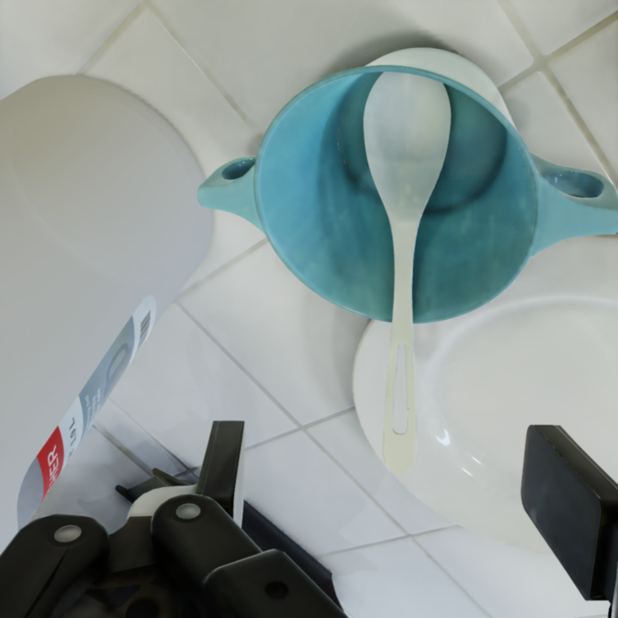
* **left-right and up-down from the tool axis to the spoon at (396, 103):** Right by 0.8 inches; up by 3.4 inches
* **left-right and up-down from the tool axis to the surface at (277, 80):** Left by 0.9 inches; up by 3.8 inches
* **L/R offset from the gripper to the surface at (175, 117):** Left by 2.7 inches
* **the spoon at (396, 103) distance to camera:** 10.2 inches
